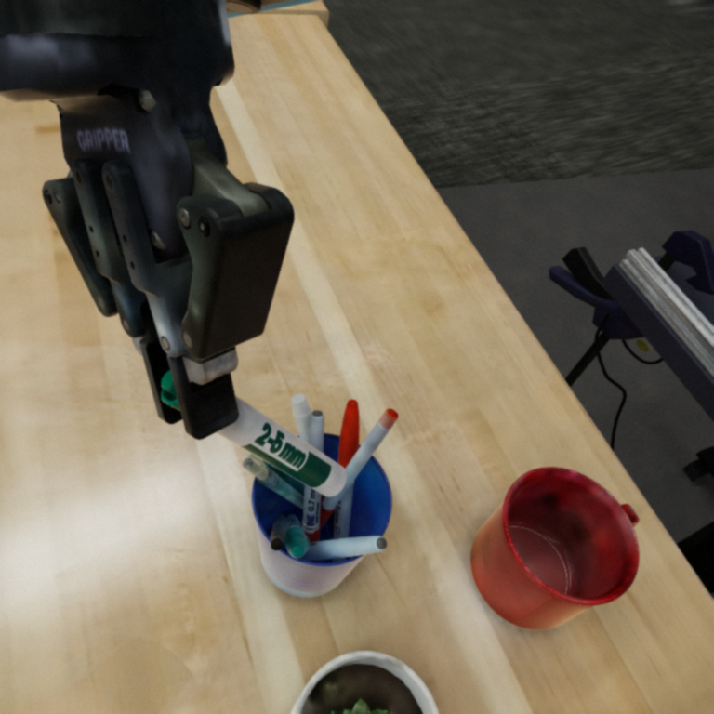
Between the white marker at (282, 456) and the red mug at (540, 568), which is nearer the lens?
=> the white marker
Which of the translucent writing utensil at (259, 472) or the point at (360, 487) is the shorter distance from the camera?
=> the translucent writing utensil at (259, 472)
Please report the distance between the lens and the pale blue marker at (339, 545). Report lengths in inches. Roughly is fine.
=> roughly 13 in
